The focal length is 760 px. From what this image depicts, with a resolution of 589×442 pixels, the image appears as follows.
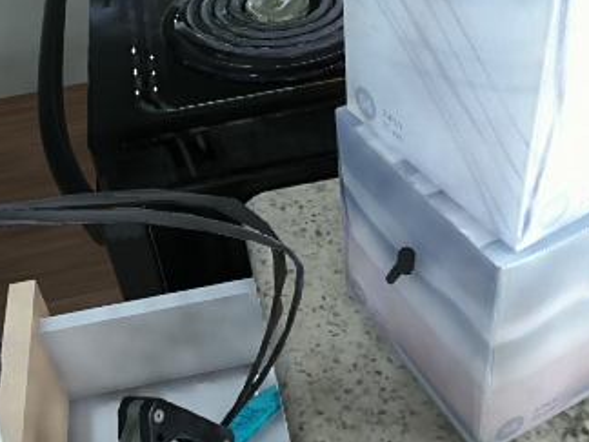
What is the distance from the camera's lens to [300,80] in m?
0.519

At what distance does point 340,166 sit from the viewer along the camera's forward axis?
0.377 metres

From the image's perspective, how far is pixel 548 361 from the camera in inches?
13.33

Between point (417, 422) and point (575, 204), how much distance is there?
14.9 centimetres

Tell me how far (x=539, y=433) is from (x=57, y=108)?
44.8 centimetres

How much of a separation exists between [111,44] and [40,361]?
0.748 feet

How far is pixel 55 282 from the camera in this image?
1.644 meters

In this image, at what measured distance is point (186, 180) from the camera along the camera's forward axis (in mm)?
495

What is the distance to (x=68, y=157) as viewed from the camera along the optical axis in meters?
0.577

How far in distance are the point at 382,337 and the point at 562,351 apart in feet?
0.344

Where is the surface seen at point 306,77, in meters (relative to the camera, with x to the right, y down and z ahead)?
(0.008, -0.099, 0.522)

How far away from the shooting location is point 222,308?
52.5cm

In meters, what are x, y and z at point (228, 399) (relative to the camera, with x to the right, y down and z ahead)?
(-0.047, 0.125, 0.551)

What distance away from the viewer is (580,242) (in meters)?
0.291

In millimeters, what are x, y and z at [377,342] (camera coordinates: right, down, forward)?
(44, 64, 417)

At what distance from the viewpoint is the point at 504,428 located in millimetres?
360

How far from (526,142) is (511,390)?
0.133m
